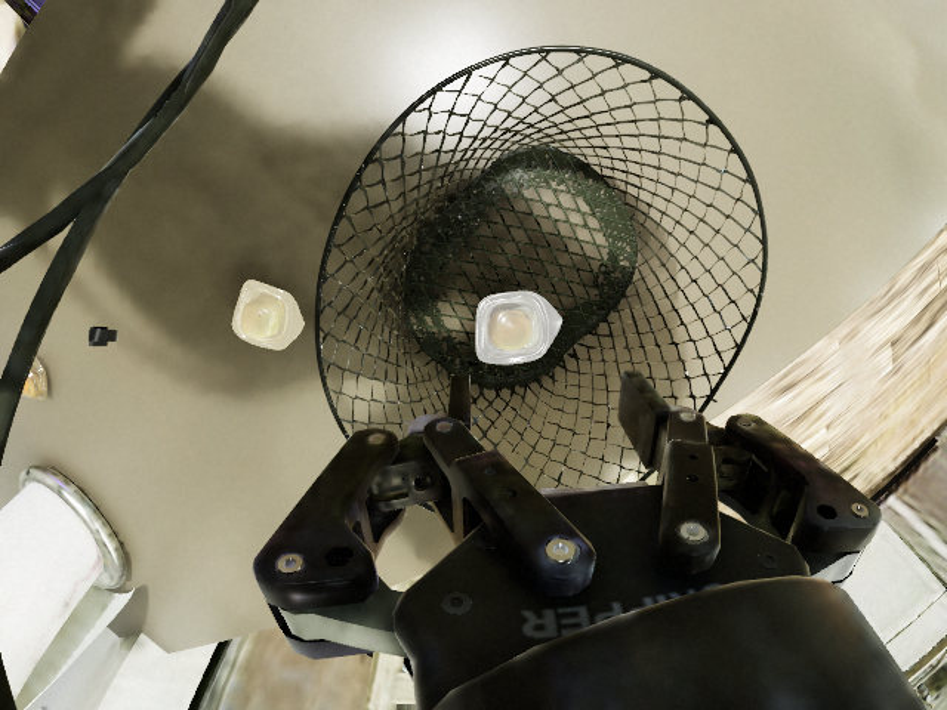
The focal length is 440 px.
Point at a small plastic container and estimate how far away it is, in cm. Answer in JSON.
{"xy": [528, 336], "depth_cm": 23.6}
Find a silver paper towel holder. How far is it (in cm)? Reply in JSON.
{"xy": [42, 475], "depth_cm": 29.7}
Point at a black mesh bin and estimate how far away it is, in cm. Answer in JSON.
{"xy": [512, 176], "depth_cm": 23.3}
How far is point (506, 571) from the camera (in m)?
0.07
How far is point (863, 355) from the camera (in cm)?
125.1
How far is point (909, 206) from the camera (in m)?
0.23
